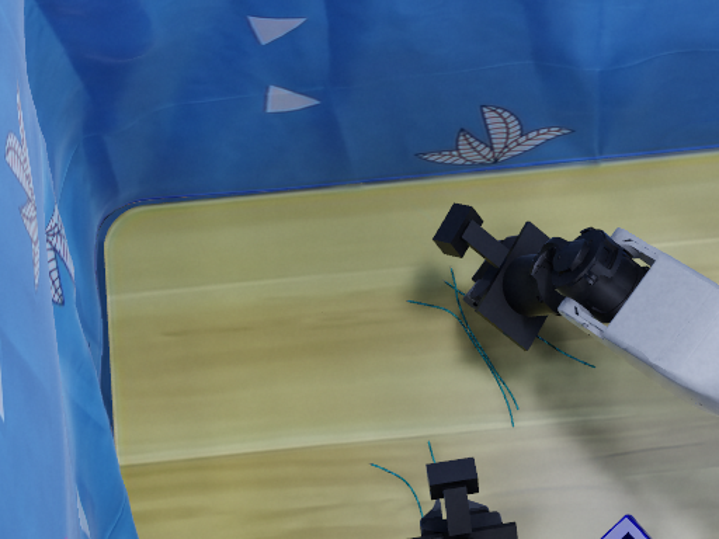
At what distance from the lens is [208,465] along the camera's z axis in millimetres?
2300

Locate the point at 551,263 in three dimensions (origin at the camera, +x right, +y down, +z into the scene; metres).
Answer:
(0.173, -0.006, 2.169)

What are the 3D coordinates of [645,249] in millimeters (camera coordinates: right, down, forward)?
(249, -18, 2100)

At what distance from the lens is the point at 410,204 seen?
7.786ft

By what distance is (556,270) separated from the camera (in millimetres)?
2119

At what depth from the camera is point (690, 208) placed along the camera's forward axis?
2.352 meters

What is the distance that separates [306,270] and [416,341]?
0.131 meters

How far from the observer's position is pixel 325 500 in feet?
7.485

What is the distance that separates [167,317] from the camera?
2351 millimetres

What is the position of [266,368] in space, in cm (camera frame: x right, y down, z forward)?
(-9.0, 9.6, 232.8)

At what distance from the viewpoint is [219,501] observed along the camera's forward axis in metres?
2.288

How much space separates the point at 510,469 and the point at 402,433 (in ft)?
0.358

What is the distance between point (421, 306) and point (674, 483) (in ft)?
0.976

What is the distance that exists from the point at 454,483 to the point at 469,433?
23.1 centimetres

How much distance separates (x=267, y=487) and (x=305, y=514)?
0.045m

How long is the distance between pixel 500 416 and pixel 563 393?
64mm

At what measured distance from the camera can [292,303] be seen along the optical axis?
7.702ft

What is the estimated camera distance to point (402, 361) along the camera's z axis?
7.615 ft
